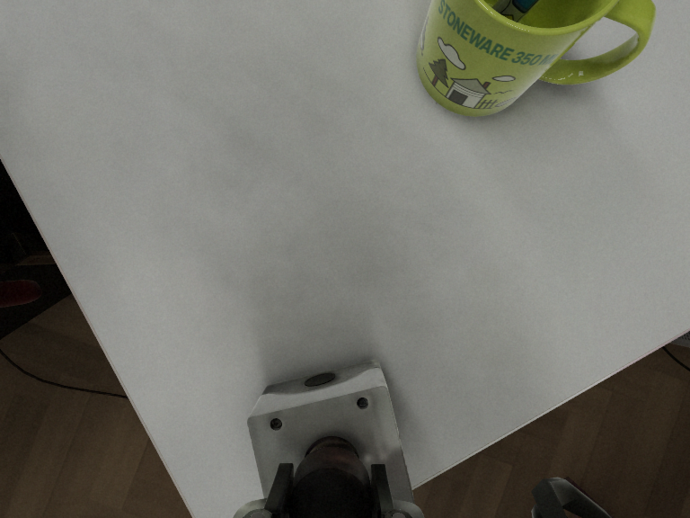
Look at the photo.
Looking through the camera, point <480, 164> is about 265 millimetres away.
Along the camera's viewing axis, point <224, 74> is 266 millimetres out.
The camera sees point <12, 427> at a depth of 963 millimetres.
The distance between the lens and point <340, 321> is 261 millimetres.
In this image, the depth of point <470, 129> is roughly 266 millimetres.
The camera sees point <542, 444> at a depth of 980 millimetres.
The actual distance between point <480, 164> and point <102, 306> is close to 285 millimetres.
